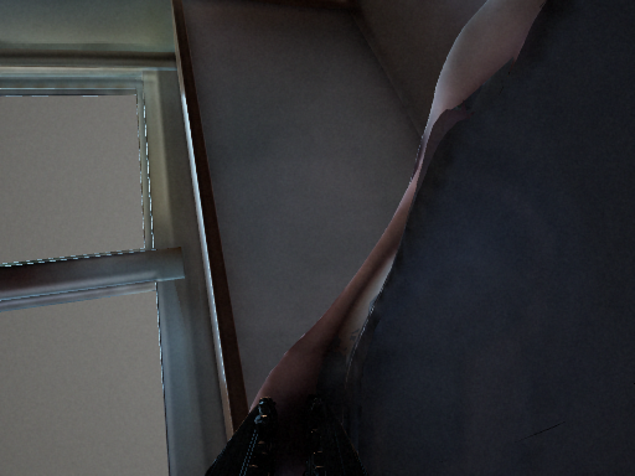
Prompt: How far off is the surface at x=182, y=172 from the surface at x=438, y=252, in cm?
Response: 91.9

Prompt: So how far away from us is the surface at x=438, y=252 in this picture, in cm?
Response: 8.4

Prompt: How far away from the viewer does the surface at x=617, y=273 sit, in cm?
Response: 10.9

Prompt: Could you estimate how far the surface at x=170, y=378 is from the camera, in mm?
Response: 692

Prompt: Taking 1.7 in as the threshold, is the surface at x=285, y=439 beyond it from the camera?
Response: yes

